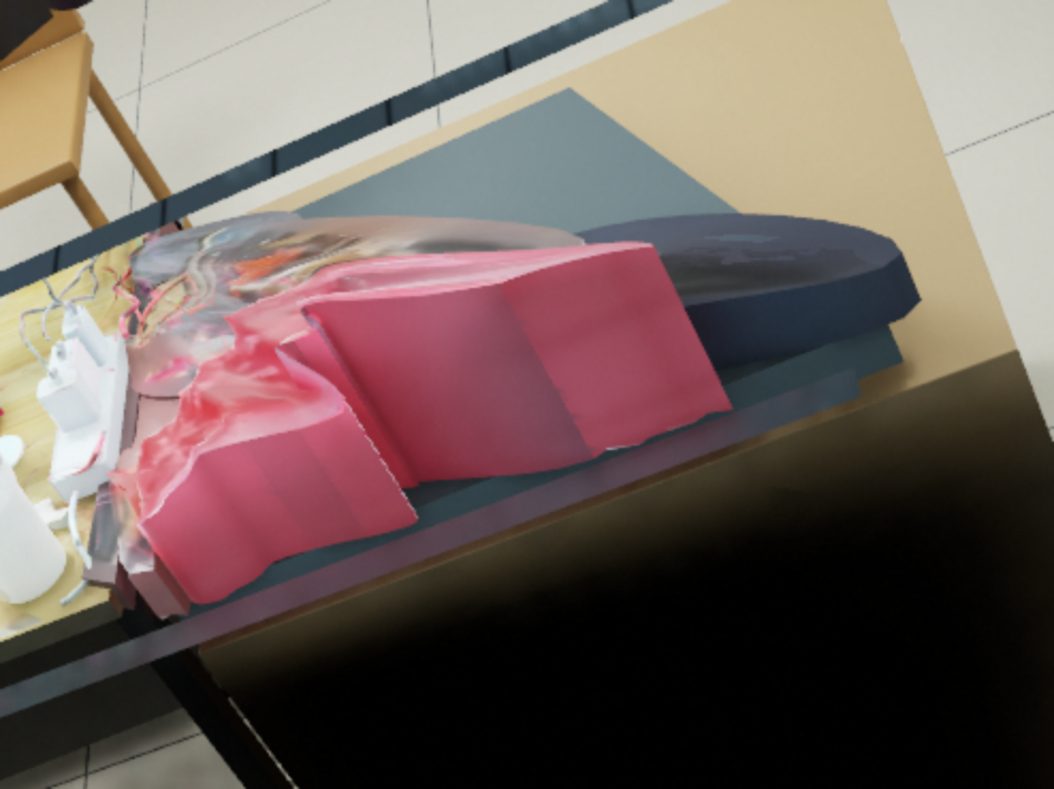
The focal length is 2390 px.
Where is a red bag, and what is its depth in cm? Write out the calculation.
Location: (459, 389)
Edge pixels: (353, 260), (434, 479)
Span in pixels = sqrt((434 - 353)**2 + (479 - 260)**2) = 233 px
True span ~ 21.4 cm
Depth = focal length * true span / span in pixels = 2390 * 21.4 / 233 = 219.5 cm
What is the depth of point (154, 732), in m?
3.271
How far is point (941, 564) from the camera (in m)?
2.202
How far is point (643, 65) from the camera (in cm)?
260.7
